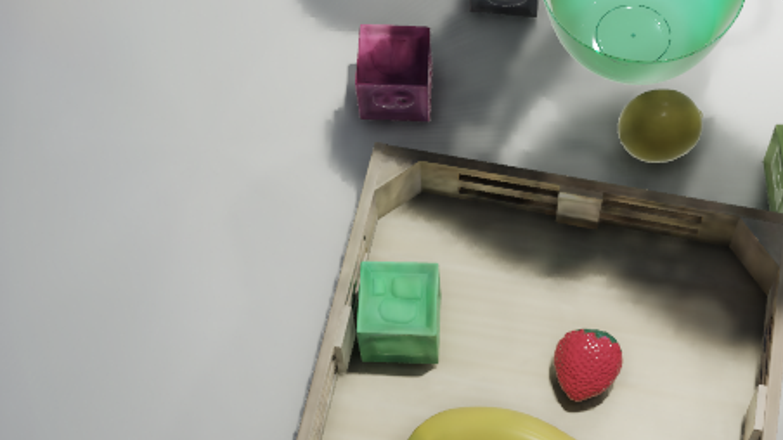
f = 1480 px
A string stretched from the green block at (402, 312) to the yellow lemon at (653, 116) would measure 23.7 cm.
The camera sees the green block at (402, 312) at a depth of 99.4 cm.
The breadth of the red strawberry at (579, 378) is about 4.7 cm.
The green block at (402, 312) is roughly 5.6 cm across.
